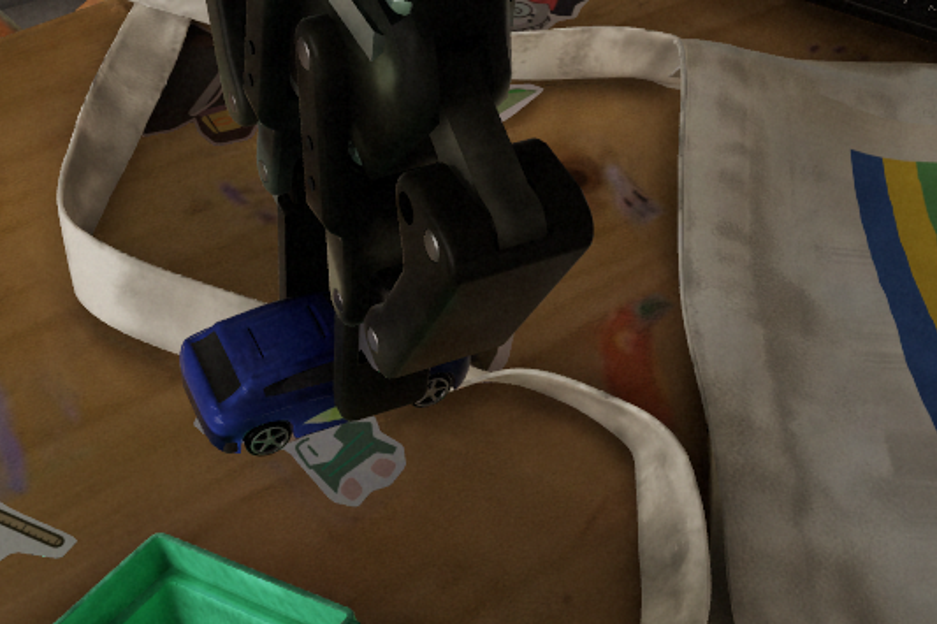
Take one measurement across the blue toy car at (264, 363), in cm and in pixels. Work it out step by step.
True size: about 3.2 cm
Edges: (247, 311), (289, 439)
Size in the image = sqrt((289 - 247)^2 + (439 - 311)^2) = 135 px
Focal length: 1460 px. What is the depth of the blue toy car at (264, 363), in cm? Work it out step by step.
Depth = focal length * true size / size in the image = 1460 * 3.2 / 135 = 34.6 cm
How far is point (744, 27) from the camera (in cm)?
59.9
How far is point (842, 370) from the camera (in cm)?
47.0
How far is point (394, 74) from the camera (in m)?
0.24
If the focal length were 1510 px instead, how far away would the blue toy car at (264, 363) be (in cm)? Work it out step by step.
Depth = focal length * true size / size in the image = 1510 * 3.2 / 135 = 35.8 cm
